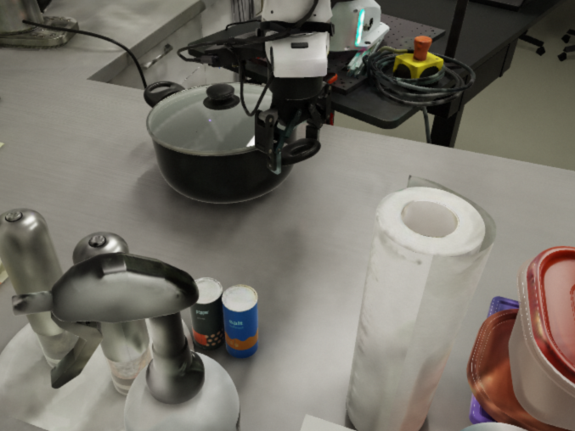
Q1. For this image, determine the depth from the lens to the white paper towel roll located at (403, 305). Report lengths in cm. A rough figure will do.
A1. 43 cm.

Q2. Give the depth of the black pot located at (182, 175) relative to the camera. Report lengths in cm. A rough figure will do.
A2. 82 cm.

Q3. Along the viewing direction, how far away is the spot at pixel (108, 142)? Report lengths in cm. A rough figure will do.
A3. 101 cm.

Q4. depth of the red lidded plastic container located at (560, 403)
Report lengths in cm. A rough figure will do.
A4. 44 cm.

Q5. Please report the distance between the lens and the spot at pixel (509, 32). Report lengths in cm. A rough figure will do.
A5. 142 cm.

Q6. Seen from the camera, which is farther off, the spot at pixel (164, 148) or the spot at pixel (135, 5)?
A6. The spot at pixel (135, 5).

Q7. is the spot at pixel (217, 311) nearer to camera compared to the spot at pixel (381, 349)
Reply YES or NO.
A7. NO.

